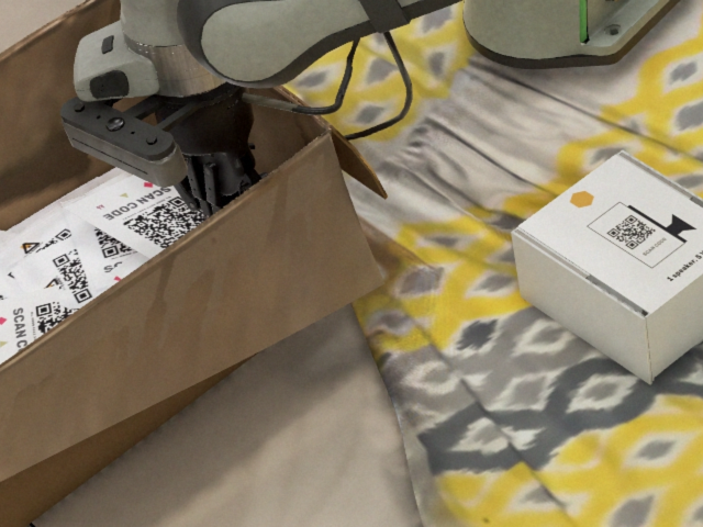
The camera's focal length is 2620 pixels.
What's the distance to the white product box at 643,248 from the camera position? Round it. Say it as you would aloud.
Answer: two hundred two centimetres
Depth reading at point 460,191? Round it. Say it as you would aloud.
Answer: two hundred twenty-one centimetres
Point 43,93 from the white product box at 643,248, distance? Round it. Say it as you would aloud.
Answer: fifty-three centimetres
